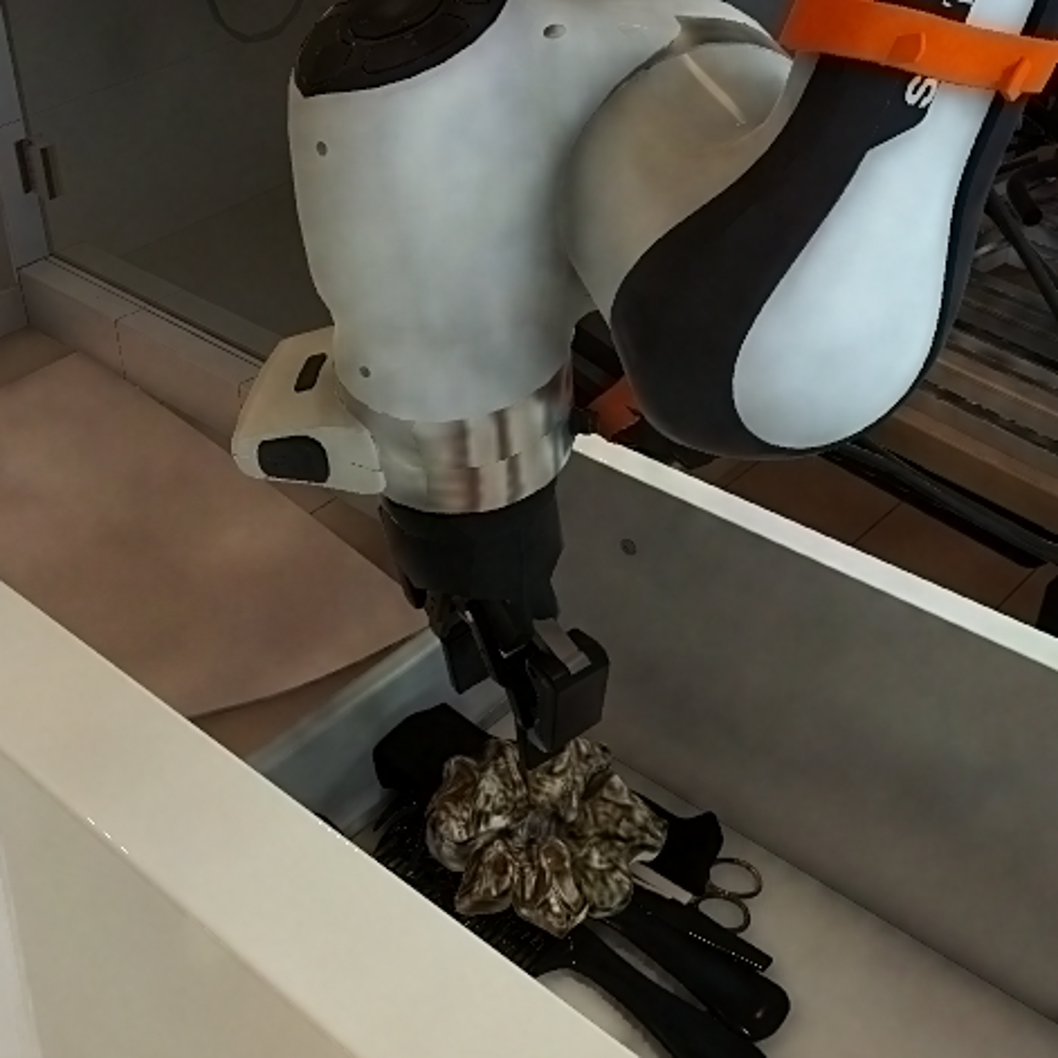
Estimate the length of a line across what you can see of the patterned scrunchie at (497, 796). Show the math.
Actual span ≈ 9.5 cm
Edges: (453, 871), (631, 792)
Span in pixels = √((631 - 453)² + (871 - 792)²) = 195 px
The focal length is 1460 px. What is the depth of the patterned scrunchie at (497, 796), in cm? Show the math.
Distance from the camera = focal length × actual span / span in pixels = 1460 × 9.5 / 195 = 71.1 cm
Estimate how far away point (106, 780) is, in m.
0.45
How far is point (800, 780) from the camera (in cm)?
70.4
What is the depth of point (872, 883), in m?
0.70
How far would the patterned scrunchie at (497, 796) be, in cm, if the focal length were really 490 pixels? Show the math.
Distance from the camera = focal length × actual span / span in pixels = 490 × 9.5 / 195 = 23.9 cm
